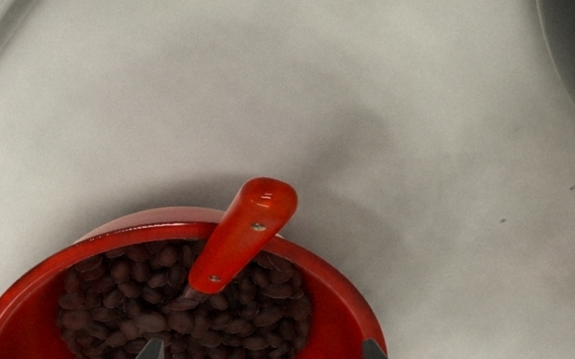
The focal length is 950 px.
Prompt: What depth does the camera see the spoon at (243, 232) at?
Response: 29.1cm.

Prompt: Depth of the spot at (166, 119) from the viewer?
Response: 36.5cm.

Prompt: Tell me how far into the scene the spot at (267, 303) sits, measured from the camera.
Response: 39.5cm.

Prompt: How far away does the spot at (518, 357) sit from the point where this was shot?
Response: 45.5cm.

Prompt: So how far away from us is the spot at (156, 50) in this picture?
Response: 34.9cm.

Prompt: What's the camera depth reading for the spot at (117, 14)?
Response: 34.0cm.

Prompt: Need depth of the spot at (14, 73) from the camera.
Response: 34.7cm.

